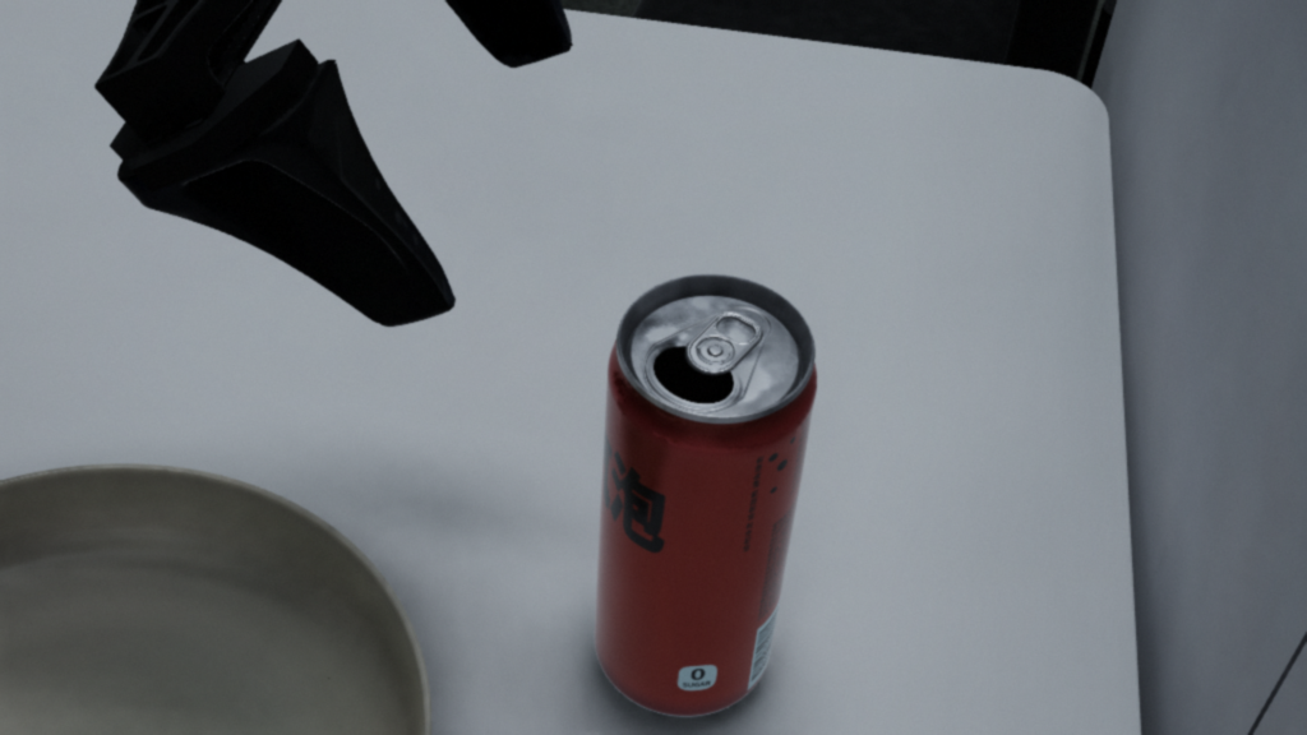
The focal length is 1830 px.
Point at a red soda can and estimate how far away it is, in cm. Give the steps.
Pixel: (686, 389)
Edge pixels: (601, 490), (797, 500)
Size in the image = √((797 − 601)² + (500 − 490)²) = 196 px
Physical size ≈ 5.6 cm
Distance from the camera = focal length × physical size / size in the image = 1830 × 5.6 / 196 = 52.3 cm
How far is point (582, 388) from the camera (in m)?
0.676
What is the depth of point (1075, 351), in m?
0.702
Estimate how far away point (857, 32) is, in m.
1.330
